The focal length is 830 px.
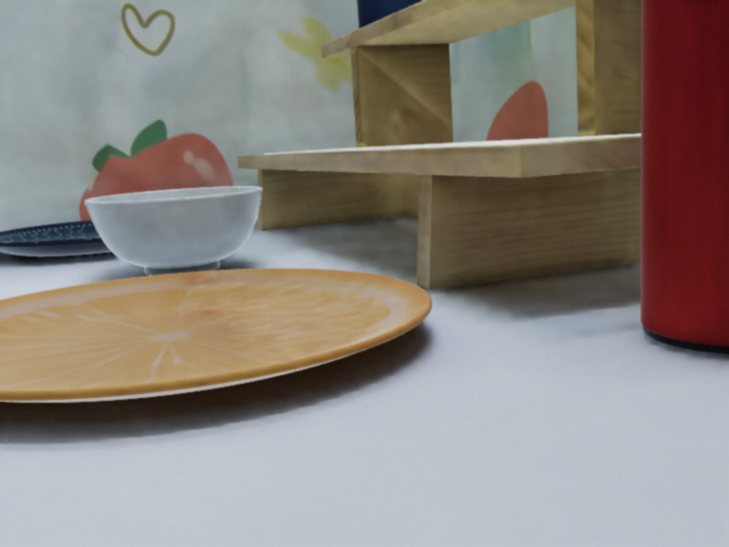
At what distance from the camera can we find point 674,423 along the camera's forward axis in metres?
0.217

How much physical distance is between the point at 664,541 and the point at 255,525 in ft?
0.264

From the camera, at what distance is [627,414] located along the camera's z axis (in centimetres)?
22.5

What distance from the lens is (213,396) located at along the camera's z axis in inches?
10.38

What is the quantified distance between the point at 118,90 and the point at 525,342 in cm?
66.1

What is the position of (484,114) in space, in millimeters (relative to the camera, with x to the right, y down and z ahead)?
(122, -161, 846)

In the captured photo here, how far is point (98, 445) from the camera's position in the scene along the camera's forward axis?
226mm

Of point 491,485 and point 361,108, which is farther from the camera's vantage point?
point 361,108

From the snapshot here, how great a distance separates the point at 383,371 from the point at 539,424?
0.235ft

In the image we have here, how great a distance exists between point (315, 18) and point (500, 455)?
800mm

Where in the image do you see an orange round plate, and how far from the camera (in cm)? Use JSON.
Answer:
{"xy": [177, 349], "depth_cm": 30.9}

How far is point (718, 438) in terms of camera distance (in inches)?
8.05

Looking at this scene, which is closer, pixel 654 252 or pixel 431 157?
pixel 654 252

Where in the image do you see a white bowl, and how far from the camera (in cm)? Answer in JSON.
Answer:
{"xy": [126, 219], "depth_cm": 48.6}

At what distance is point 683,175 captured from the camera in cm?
27.1

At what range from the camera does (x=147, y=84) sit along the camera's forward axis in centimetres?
86.2

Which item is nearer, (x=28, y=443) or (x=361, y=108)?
(x=28, y=443)

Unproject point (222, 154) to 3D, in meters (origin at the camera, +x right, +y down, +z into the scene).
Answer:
(-0.154, -0.129, 0.905)

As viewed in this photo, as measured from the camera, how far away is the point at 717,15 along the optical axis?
0.841 feet
